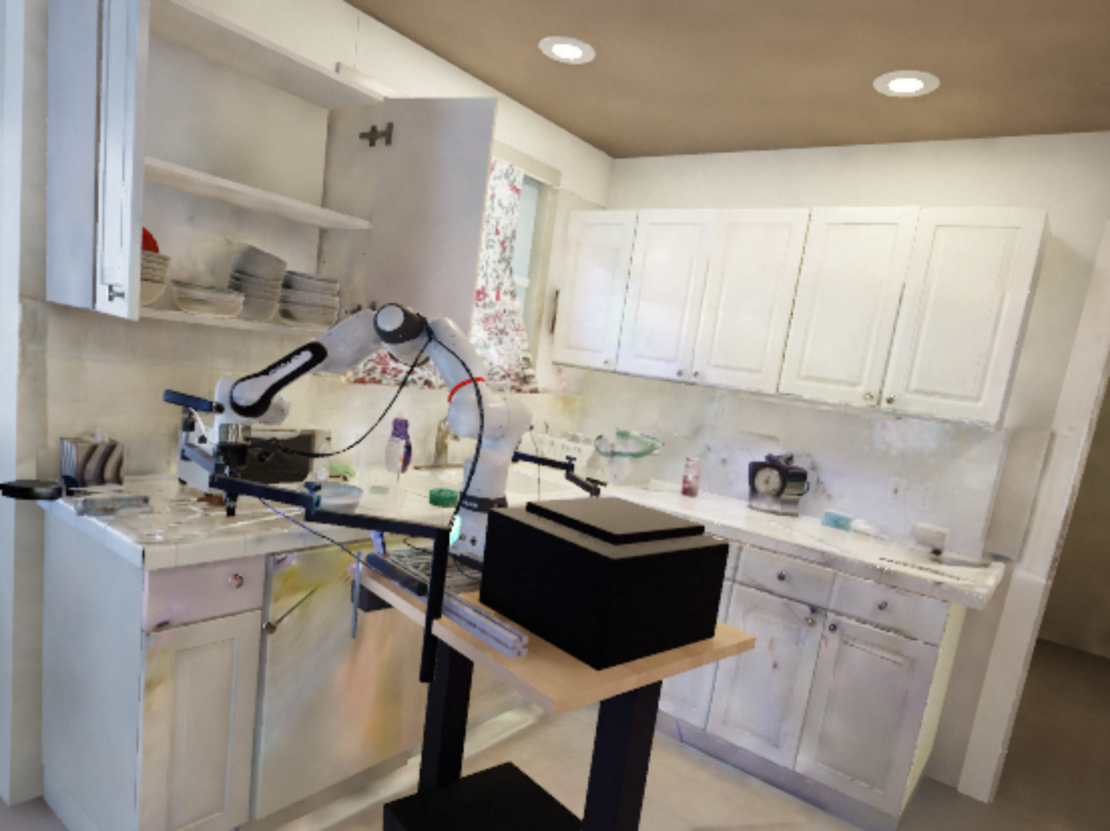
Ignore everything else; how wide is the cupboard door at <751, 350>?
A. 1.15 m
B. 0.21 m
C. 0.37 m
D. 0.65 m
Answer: C
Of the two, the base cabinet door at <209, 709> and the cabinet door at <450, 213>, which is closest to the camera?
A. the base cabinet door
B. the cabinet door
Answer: A
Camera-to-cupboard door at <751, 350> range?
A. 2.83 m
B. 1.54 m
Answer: A
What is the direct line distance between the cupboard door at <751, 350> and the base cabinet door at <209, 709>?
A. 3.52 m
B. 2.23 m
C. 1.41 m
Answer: B
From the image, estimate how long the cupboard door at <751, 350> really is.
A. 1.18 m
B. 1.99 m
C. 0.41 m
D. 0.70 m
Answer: D
